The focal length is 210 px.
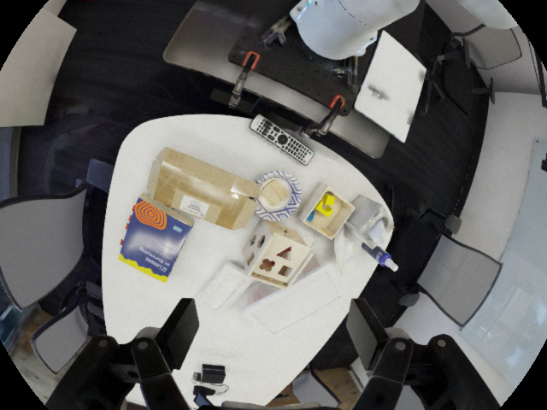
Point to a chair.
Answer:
[75,325]

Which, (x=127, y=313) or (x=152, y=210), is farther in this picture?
(x=127, y=313)

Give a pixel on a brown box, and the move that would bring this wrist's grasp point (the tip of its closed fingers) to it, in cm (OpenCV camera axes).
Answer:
(208, 184), offset (-16.3, -10.9, 39.5)

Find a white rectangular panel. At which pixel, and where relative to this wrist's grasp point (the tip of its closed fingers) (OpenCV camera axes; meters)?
(389,77), offset (0.315, -0.406, 0.319)

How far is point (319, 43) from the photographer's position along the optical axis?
31.5cm

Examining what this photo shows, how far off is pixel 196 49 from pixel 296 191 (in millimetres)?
465

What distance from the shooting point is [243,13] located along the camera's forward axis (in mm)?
332

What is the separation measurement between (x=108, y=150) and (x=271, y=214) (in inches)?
49.39

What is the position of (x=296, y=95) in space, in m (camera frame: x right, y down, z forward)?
(0.050, -0.244, 0.420)

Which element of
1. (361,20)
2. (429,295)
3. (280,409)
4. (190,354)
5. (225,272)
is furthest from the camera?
(429,295)

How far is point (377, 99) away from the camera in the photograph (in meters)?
0.448

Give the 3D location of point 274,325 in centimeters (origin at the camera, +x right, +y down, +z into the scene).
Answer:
(0.5, 43.3, 66.6)

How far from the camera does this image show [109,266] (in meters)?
0.582

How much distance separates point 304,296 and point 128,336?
33.95 inches

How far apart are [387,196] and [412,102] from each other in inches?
53.42

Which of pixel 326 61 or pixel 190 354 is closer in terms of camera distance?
pixel 326 61

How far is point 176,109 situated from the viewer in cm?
111.8

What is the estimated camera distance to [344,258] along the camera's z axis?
0.697 m

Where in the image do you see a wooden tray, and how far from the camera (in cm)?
(336, 219), 69.2 cm

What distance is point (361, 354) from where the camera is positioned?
0.253 ft

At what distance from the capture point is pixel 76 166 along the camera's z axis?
1.029 m
